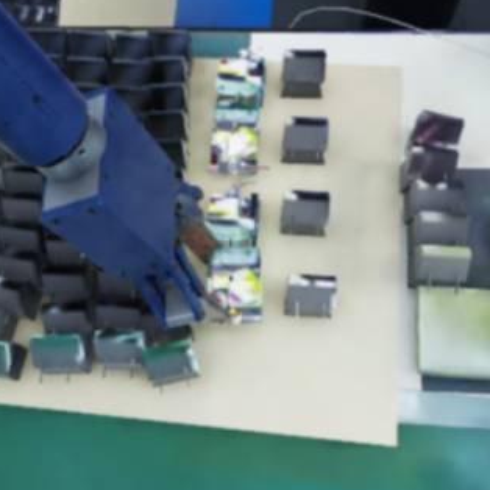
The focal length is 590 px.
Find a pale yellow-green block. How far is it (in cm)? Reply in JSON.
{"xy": [467, 325], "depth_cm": 48.8}
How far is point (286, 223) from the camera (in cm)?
52.2
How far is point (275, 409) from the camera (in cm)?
49.1
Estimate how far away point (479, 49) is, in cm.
60.2
